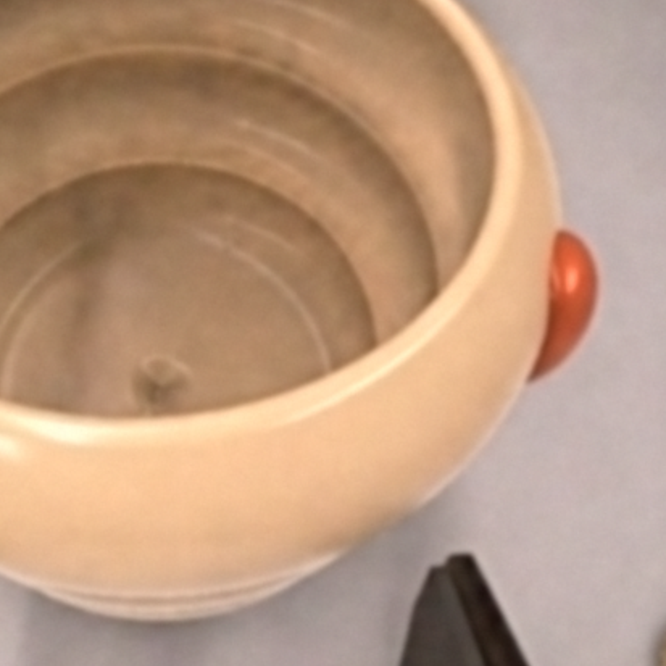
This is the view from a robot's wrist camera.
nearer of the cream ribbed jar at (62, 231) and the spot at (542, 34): cream ribbed jar at (62, 231)
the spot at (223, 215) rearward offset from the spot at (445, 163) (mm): 65
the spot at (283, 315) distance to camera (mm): 173
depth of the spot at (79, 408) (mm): 154
